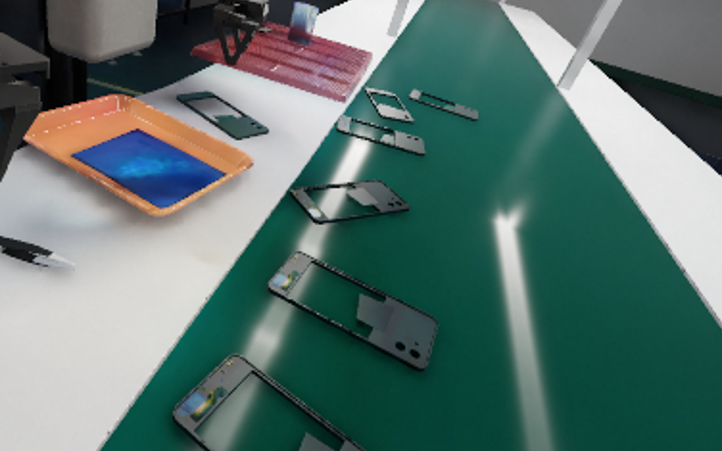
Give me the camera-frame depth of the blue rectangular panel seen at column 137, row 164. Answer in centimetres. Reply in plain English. Measured from the camera, the blue rectangular panel seen at column 137, row 164 is 52.6 centimetres away.
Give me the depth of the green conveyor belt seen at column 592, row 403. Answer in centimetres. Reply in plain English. Measured from the camera, the green conveyor belt seen at column 592, row 403 is 47.7 centimetres away.
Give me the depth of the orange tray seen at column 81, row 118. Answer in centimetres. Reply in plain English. Measured from the camera, the orange tray seen at column 81, row 118 is 56.4 centimetres away.
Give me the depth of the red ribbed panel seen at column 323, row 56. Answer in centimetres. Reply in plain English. Measured from the camera, the red ribbed panel seen at column 323, row 56 is 113.7 centimetres away.
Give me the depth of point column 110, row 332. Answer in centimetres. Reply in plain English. Measured from the camera, point column 110, row 332 is 34.0 centimetres away.
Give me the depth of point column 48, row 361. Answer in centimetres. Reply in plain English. Measured from the camera, point column 48, row 361 is 30.4 centimetres away.
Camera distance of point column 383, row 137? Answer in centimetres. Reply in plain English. Point column 383, row 137 has a depth from the camera of 85.3 centimetres.
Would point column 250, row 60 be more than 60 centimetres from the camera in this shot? yes
